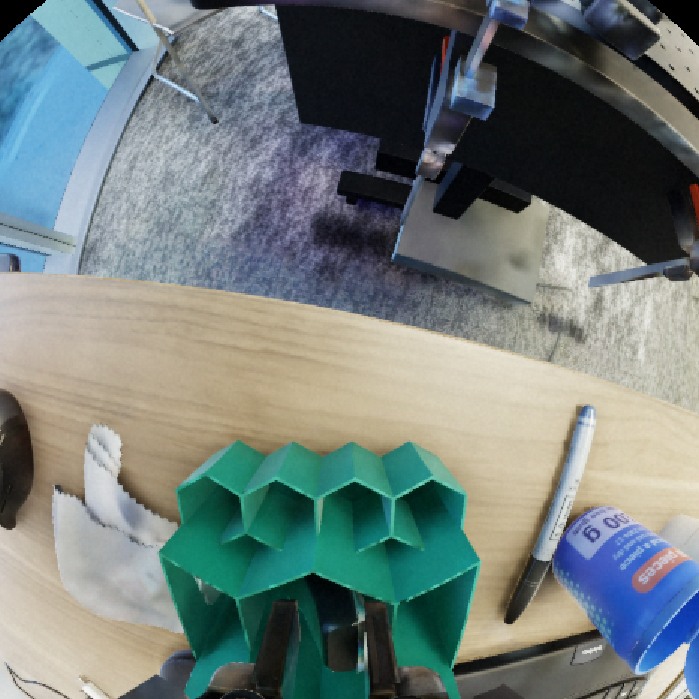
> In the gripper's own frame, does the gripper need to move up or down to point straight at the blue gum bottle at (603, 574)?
Shift down.
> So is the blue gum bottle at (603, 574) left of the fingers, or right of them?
Right, as far as I can tell.
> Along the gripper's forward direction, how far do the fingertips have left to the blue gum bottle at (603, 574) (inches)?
0.6 in in the pointing direction.
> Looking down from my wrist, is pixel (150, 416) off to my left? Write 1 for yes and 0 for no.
1
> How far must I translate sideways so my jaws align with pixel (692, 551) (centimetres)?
23.5 cm right or so.
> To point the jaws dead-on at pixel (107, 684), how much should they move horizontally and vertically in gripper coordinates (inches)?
Move the gripper 9.3 in left and 9.2 in down.
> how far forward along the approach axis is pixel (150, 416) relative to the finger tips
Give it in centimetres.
6.0 cm or so.
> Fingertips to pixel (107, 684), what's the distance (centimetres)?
Around 33.7 cm to pixel (107, 684).
